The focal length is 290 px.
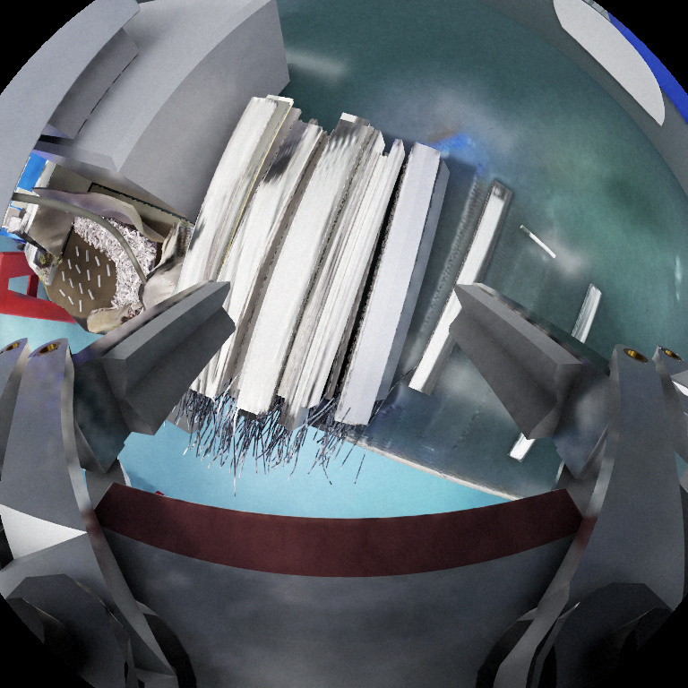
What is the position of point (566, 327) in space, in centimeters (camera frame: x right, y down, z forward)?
(29.3, -2.2, 30.7)

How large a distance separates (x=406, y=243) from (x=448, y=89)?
0.895ft

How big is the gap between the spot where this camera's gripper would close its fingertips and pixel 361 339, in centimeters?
12.8

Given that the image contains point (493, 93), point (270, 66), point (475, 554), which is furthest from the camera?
point (493, 93)

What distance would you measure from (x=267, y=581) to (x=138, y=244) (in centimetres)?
33.0

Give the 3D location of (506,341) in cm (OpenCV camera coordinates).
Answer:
(4.3, -0.1, 6.9)

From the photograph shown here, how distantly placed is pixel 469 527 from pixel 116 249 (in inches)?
14.96

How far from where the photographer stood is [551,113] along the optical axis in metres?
0.27

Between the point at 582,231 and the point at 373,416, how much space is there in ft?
1.27

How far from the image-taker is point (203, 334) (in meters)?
0.09

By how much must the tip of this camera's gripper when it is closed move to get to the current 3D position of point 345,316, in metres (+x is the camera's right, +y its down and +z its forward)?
(0.002, -0.003, 0.138)

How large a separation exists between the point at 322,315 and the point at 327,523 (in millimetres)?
226

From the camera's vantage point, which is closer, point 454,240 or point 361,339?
point 361,339

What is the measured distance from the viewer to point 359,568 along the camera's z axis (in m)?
0.02

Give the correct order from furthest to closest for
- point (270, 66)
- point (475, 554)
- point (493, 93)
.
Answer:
1. point (493, 93)
2. point (270, 66)
3. point (475, 554)

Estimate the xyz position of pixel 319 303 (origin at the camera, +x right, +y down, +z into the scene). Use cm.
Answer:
(-2.0, -3.4, 24.1)

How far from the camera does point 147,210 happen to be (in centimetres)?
26.5

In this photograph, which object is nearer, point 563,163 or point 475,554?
point 475,554

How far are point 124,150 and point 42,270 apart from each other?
1.017ft

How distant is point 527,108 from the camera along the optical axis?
273 mm

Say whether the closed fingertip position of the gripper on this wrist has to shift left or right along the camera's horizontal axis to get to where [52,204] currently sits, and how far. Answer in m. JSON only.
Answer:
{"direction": "left", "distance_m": 0.201}

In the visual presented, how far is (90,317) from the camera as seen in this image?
25.5 cm

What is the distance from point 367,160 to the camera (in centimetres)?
22.7

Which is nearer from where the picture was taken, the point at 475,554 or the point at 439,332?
the point at 475,554

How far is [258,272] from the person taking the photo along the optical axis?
234 millimetres

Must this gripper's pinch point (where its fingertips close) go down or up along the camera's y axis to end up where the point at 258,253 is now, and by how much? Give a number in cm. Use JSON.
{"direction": "up", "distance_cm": 5.4}

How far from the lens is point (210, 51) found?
12.6 cm
